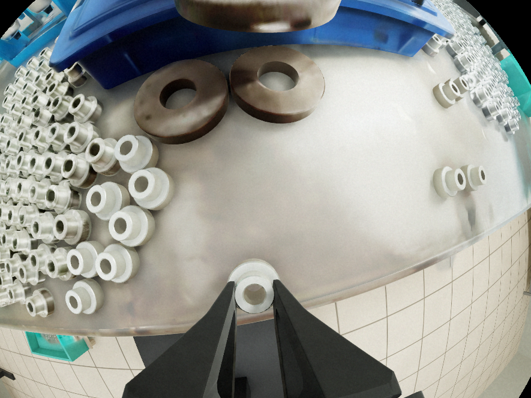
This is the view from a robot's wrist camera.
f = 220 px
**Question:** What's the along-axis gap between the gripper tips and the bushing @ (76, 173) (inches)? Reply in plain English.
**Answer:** I'd say 2.1 inches.

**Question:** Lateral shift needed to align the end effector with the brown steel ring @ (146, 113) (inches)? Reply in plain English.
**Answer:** 3.1 inches left, approximately.

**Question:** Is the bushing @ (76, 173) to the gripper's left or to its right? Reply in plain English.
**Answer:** Hmm, left.

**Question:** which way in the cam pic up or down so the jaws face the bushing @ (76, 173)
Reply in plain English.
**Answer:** Up, in the camera frame.

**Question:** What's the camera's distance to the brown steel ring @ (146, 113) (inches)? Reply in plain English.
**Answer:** Somewhere near 5.3 inches.

